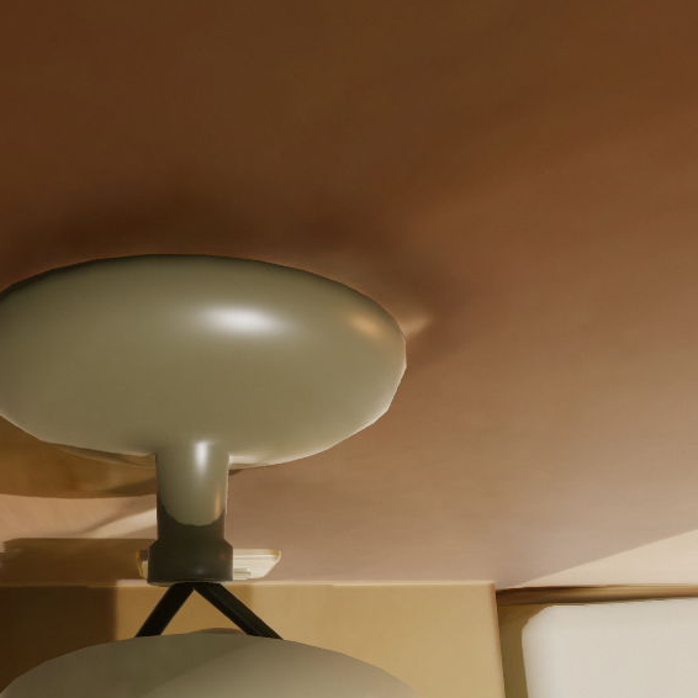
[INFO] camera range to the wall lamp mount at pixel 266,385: 0.170m
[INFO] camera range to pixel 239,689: 0.148m
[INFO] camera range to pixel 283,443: 0.196m
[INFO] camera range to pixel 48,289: 0.156m
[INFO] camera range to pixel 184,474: 0.183m
